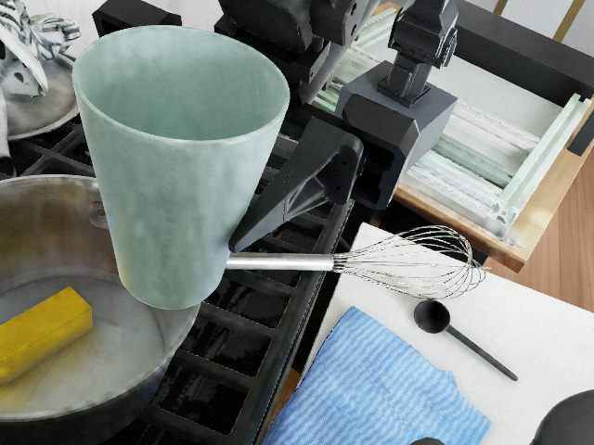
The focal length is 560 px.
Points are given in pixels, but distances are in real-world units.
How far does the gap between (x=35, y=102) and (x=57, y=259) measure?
0.236 metres

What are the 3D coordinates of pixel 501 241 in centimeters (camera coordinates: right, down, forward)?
(33.5, 3.1, 92.0)

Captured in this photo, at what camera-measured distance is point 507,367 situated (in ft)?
1.774

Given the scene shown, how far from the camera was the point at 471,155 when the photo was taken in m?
0.967

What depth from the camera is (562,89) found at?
122.4 centimetres

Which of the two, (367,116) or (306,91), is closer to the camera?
(367,116)

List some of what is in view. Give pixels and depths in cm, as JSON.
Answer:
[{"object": "light green cup", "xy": [211, 91], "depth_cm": 28.3}, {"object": "metal whisk", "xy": [316, 259], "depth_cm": 51.8}, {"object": "yellow block", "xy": [14, 337], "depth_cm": 38.6}, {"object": "grate", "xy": [250, 424], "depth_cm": 41.1}]

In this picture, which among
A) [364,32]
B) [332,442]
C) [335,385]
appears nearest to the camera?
[332,442]

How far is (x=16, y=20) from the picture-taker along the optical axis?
1.891 feet

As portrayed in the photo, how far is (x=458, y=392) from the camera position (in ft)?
1.640

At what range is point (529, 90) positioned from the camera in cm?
126.6

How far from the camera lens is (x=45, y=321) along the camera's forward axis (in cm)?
40.0

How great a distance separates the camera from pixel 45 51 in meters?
0.623

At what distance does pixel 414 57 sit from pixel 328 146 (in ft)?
1.951

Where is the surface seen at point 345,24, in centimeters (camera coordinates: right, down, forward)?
(2.2, -9.1, 25.7)

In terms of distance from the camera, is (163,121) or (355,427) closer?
(163,121)

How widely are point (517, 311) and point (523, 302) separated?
0.017 metres

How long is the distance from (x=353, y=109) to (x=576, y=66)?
46.49 inches
